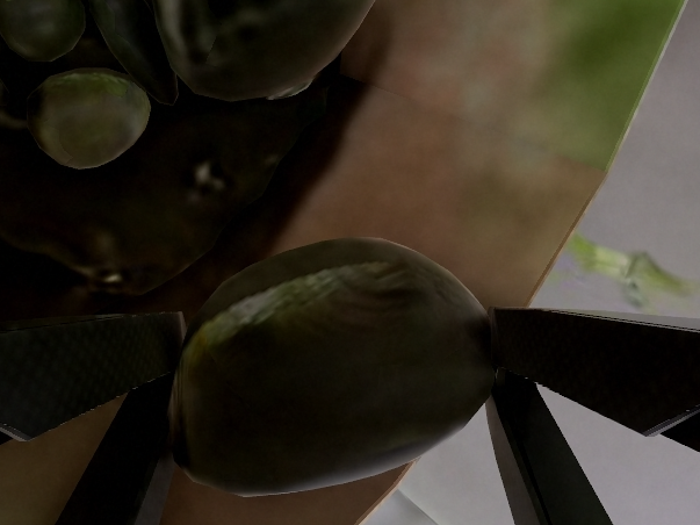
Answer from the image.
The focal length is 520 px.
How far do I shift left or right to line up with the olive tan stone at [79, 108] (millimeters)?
46 to the left
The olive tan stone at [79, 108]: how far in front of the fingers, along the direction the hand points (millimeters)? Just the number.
17
